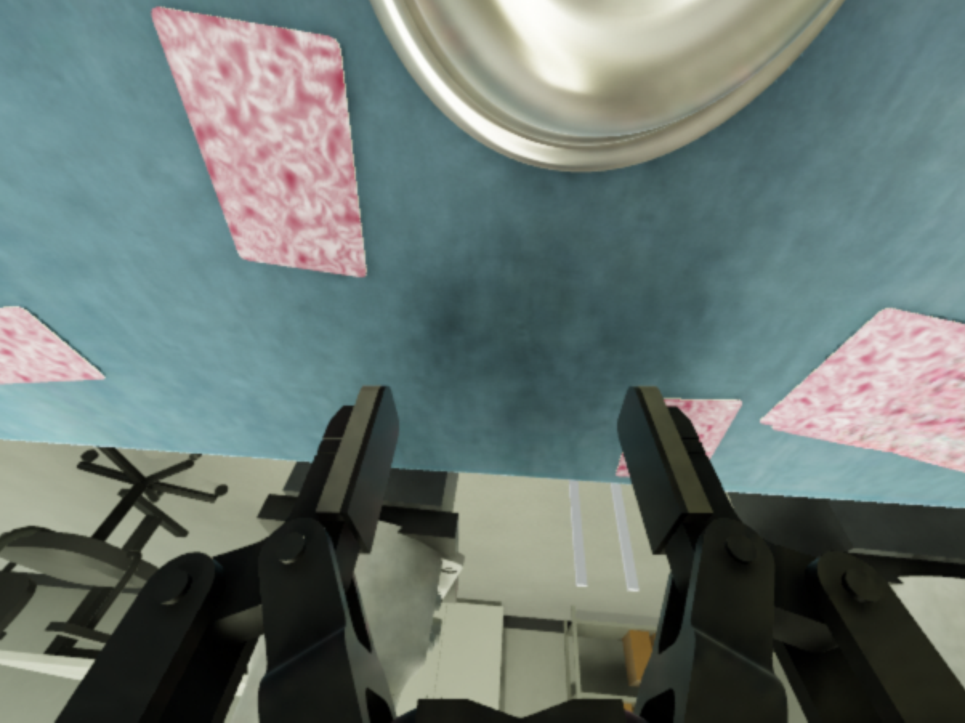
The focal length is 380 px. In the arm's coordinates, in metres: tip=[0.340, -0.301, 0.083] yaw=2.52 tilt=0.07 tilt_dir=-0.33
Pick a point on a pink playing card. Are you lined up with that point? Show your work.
Pink playing card: at (271, 164)
Where the gripper would land: (516, 272)
Offset right in the image: about -0.092 m
Offset up in the image: about 0.043 m
Image right, in the arm's axes = (cos(yaw), sin(yaw)) = (cos(2.52), sin(2.52)) = (-0.813, 0.582)
Image up, in the arm's axes = (-sin(yaw), cos(yaw)) = (-0.582, -0.813)
Move = offset right * image right + offset up * image up = -0.092 * (-0.813, 0.582) + 0.043 * (-0.582, -0.813) = (0.050, -0.089) m
New position = tip + move = (0.340, -0.301) + (0.050, -0.089) = (0.390, -0.390) m
Length of the move = sqrt(0.050^2 + (-0.089)^2) = 0.102 m
Lined up (within 0.02 m)? 0.102 >= 0.02, so no
